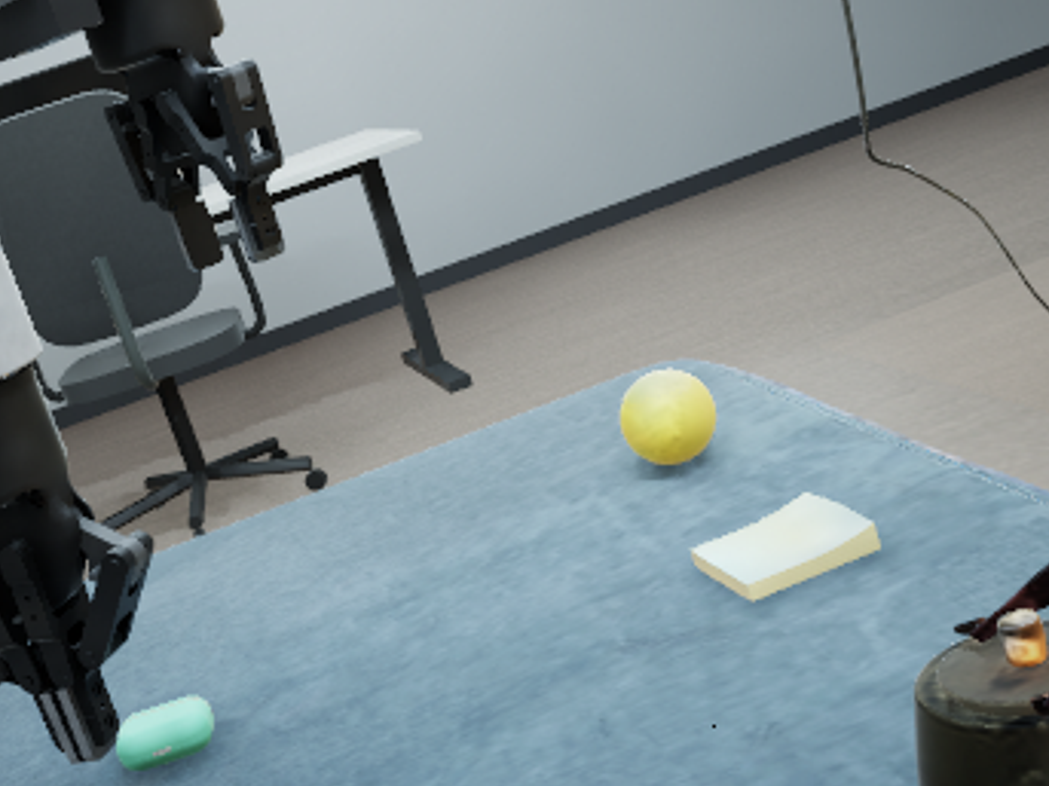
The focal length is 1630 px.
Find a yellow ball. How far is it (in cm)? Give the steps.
Location: (674, 432)
Opposite edges: (620, 417), (715, 417)
Apparent size = 715 - 620 = 95 px
Real size ≈ 6.0 cm
Distance from the camera = focal length * real size / apparent size = 1630 * 6.0 / 95 = 102.9 cm
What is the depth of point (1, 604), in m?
0.698
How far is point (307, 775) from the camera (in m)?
0.811
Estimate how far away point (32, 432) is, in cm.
66.8
